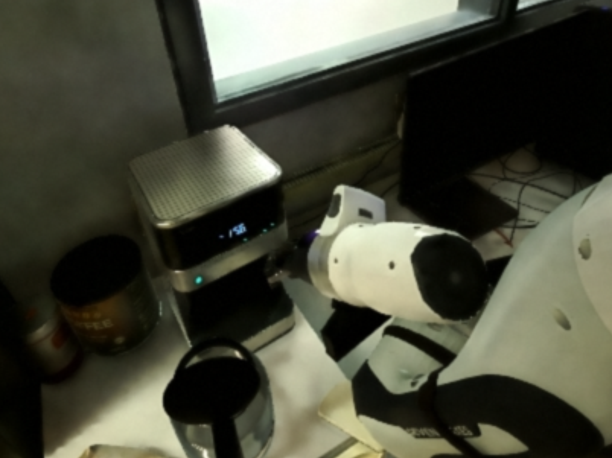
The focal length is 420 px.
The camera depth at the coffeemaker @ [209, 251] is 59.6 cm.
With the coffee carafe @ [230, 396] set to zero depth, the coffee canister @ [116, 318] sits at 21.1 cm.
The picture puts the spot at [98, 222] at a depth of 83.2 cm.
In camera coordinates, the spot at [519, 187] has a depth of 132.7 cm.
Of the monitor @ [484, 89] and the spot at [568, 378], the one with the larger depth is the monitor @ [484, 89].
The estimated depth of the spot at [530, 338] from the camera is 24.3 cm.
